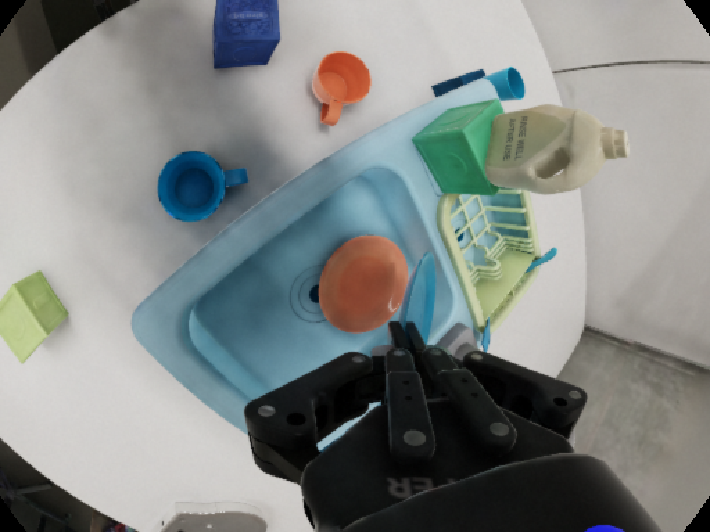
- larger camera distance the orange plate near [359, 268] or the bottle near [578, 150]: the orange plate
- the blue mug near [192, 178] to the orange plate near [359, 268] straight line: 0.178 m
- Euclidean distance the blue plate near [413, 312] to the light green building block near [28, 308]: 0.315 m
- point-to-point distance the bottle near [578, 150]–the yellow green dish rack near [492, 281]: 0.235 m
